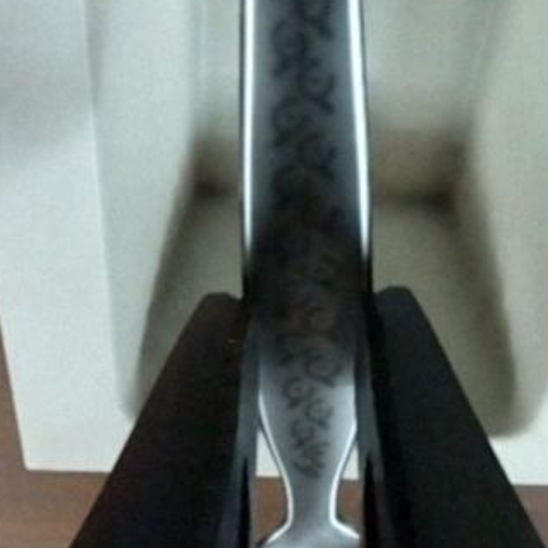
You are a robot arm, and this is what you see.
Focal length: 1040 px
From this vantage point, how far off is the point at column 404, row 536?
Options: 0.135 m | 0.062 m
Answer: 0.062 m
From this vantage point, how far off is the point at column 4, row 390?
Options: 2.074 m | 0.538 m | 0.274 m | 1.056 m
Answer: 0.274 m
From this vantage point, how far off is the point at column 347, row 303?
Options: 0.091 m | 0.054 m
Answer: 0.091 m
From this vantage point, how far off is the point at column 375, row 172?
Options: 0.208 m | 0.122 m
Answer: 0.208 m
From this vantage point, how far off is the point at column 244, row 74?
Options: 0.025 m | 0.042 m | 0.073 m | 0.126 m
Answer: 0.073 m
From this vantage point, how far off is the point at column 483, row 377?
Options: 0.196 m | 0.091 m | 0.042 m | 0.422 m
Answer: 0.196 m
